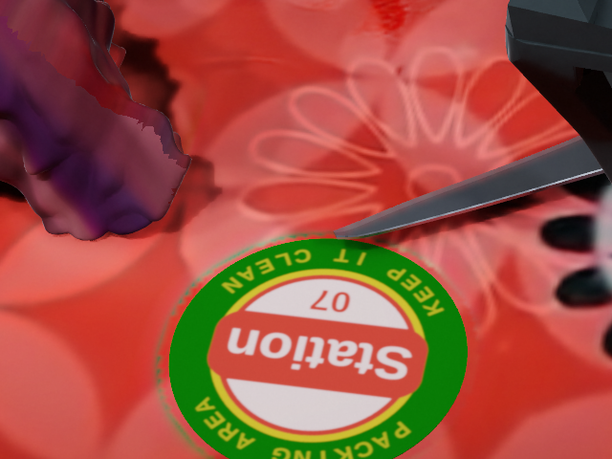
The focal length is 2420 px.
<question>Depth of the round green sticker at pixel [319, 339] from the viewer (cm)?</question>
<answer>60.3 centimeters.</answer>
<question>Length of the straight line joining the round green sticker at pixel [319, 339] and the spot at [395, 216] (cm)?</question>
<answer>4.0 centimeters.</answer>
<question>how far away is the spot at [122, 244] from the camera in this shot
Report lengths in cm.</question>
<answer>62.9 centimeters.</answer>
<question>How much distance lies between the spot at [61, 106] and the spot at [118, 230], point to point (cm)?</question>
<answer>3.7 centimeters.</answer>
